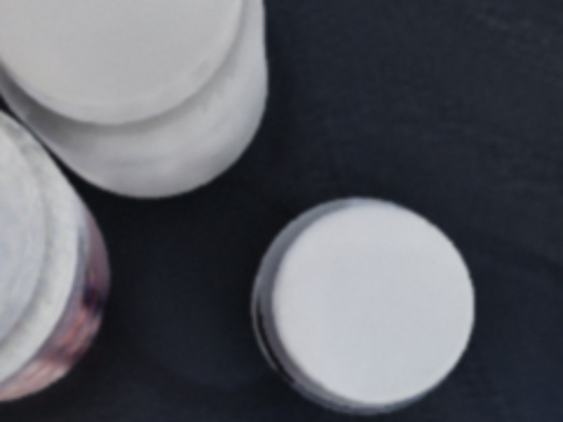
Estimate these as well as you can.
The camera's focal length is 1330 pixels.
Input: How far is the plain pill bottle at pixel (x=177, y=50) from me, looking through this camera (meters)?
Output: Its depth is about 0.17 m.
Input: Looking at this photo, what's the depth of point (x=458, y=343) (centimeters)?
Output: Somewhere near 18 cm.
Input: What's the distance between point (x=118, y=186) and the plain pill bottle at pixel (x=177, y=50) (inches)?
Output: I'd say 2 in.
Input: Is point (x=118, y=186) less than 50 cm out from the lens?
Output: Yes
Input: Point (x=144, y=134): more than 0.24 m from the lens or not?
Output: No
